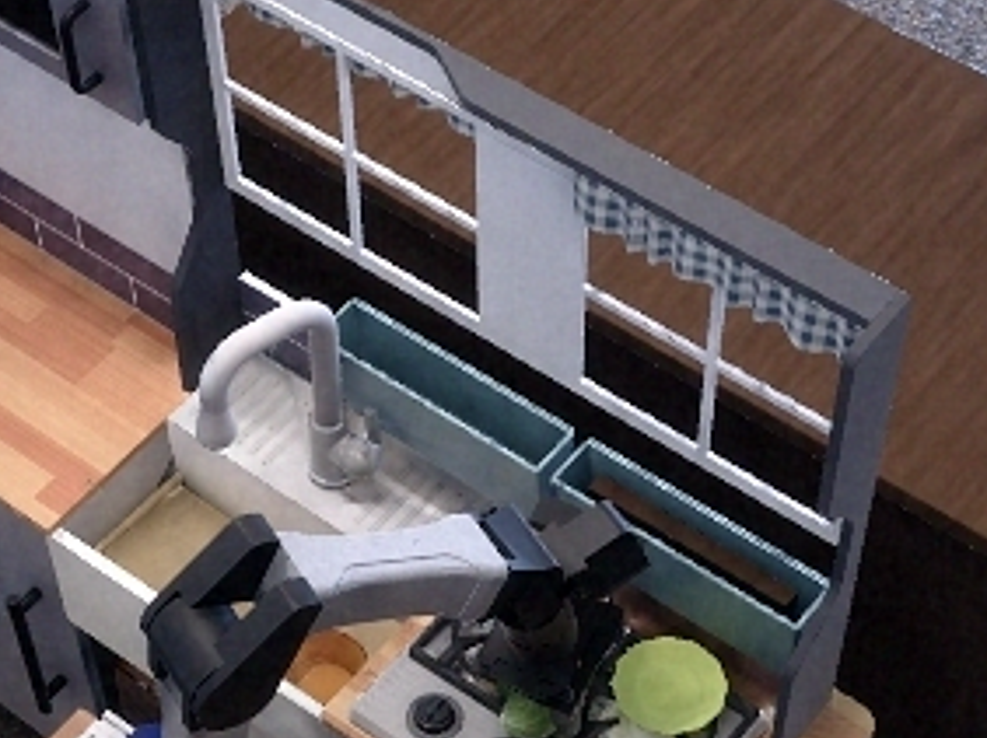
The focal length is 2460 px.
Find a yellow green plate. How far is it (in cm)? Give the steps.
Pixel: (663, 687)
Edges: (613, 685), (727, 685)
Apparent size = 727 − 613 = 114 px
Actual size ≈ 9.6 cm
Distance from the camera = focal length × actual size / apparent size = 2460 × 9.6 / 114 = 207.2 cm
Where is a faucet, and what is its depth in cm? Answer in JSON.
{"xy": [323, 379], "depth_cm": 214.0}
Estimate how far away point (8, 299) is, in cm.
239.2
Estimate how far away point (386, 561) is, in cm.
172.4
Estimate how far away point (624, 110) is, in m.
2.311
